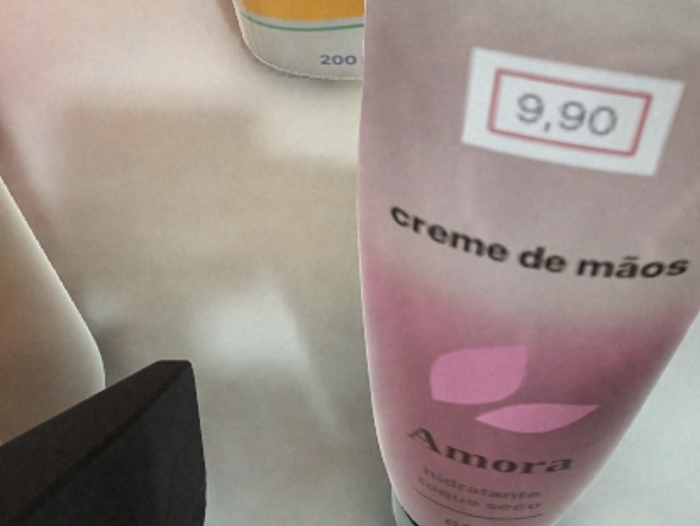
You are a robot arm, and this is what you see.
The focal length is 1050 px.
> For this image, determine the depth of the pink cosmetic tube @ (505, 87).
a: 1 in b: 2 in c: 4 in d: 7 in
c
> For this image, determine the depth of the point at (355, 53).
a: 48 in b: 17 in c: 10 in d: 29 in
c
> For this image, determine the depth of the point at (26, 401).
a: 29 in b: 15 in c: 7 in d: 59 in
c
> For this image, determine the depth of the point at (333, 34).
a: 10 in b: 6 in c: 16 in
a
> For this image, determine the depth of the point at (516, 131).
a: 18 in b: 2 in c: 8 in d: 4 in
d
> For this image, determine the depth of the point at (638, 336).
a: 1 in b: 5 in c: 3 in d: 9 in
b
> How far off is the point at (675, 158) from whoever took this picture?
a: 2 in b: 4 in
b
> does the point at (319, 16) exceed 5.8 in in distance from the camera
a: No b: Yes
b
